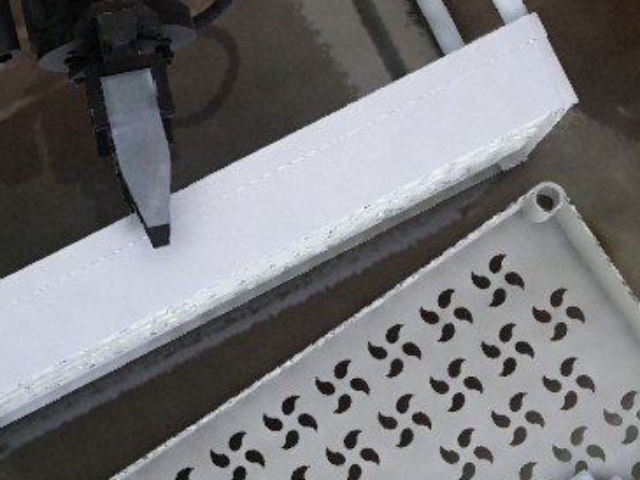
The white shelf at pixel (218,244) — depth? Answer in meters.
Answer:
approx. 1.40 meters
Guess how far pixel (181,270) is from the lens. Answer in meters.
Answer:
approx. 1.40 meters
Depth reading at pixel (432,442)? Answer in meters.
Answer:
approx. 1.58 meters
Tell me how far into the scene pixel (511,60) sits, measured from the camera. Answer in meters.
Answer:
approx. 1.42 meters
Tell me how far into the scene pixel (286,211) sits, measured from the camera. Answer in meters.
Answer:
approx. 1.40 meters
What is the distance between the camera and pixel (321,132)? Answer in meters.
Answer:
approx. 1.41 meters
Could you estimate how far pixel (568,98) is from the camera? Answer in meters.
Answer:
approx. 1.42 meters
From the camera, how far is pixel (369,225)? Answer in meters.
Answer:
approx. 1.59 meters
